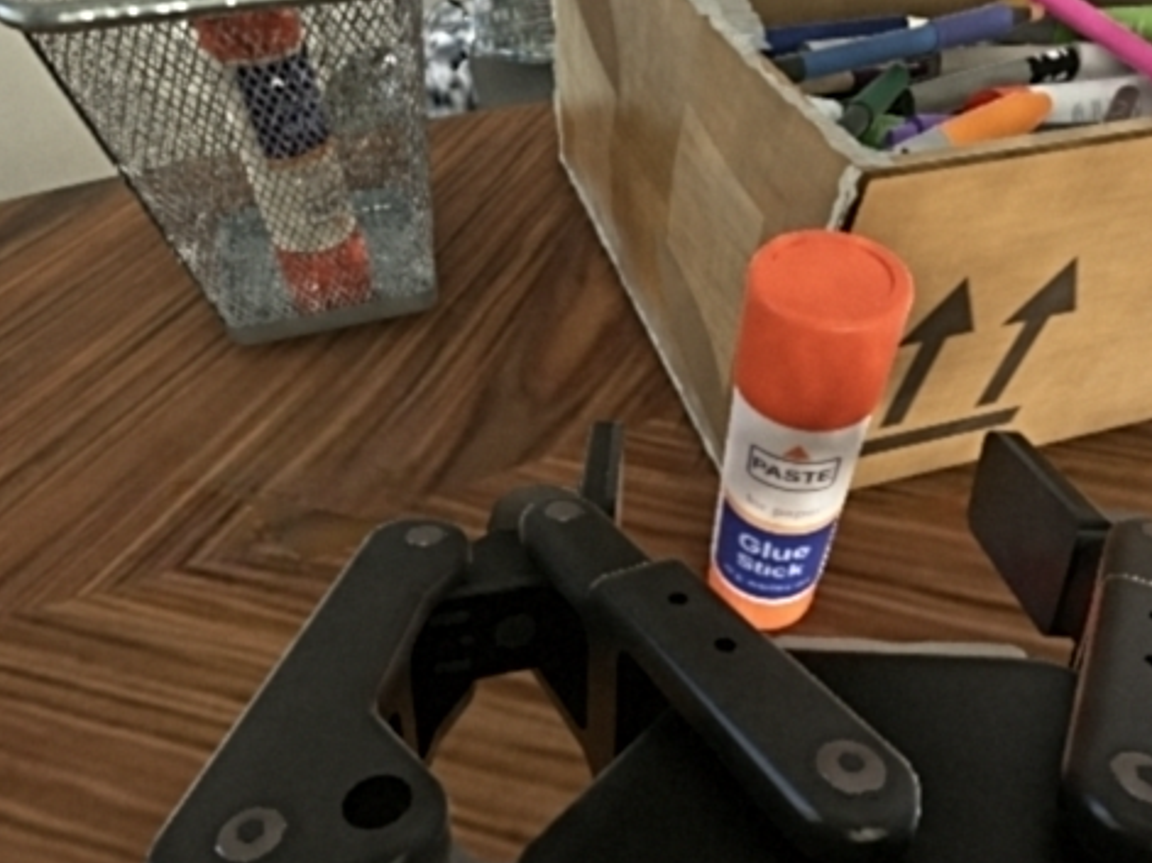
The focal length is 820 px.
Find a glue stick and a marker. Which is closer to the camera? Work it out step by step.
Glue stick: at (788, 470), depth ≈ 15.7 cm
Marker: at (1145, 23), depth ≈ 30.1 cm
Comparison: 15.7 < 30.1
Closer: glue stick
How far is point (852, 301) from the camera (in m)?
0.134
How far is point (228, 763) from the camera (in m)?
0.074
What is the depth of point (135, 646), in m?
0.197
